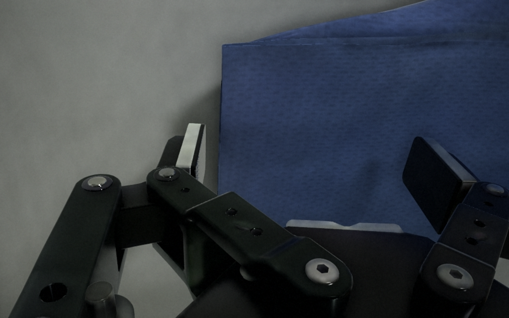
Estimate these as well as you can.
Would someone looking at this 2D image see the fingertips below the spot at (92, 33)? Yes.
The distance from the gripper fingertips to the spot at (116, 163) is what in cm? 9.3 centimeters away.
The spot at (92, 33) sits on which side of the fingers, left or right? I'd say left.
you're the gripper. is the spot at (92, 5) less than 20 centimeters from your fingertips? yes
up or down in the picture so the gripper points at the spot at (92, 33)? Up, in its own frame.
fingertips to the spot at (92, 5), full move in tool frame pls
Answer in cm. Go 8.7 centimeters left, 5.3 centimeters up and 1.7 centimeters forward.
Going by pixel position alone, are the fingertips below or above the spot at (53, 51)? The fingertips appear below the spot at (53, 51) in the frame.
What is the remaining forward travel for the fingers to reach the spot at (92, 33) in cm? 1.7 centimeters ahead.
